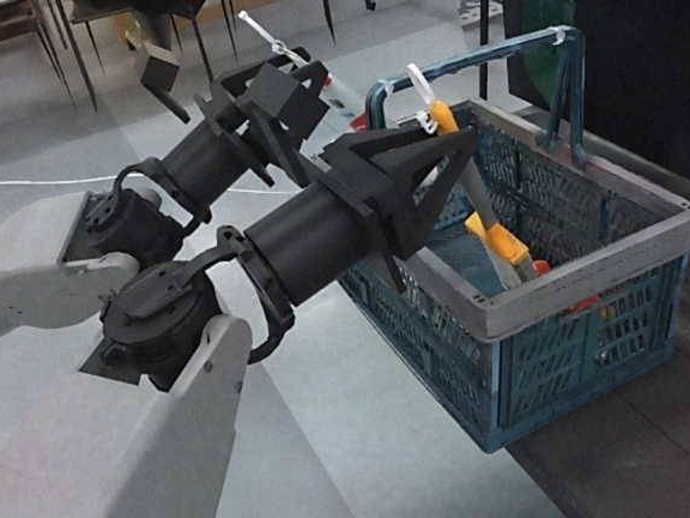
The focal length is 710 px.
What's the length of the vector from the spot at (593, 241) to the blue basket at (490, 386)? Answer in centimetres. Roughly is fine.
20
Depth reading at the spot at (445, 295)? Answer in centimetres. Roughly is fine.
52
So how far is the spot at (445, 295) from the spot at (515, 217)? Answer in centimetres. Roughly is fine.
26
